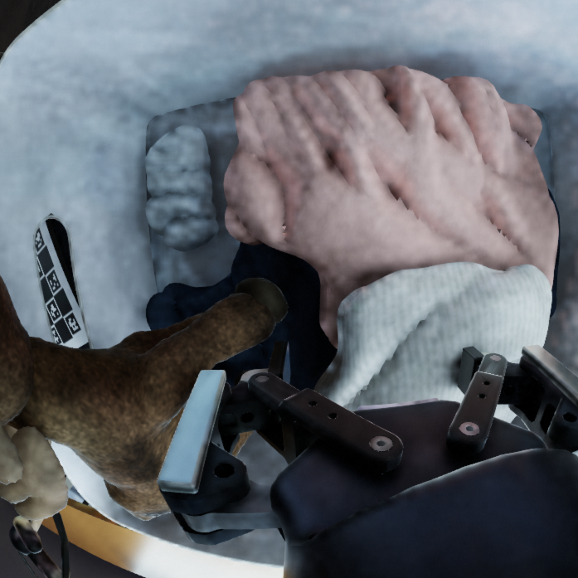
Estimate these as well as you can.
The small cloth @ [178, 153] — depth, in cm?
Roughly 18.8 centimetres.
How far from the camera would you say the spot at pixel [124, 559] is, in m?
Estimated at 0.576 metres.
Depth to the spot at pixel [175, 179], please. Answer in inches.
It's 7.5 inches away.
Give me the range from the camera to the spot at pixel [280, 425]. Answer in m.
Somewhere near 0.114 metres.
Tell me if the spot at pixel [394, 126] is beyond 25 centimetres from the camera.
no
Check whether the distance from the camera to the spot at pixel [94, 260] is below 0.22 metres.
yes
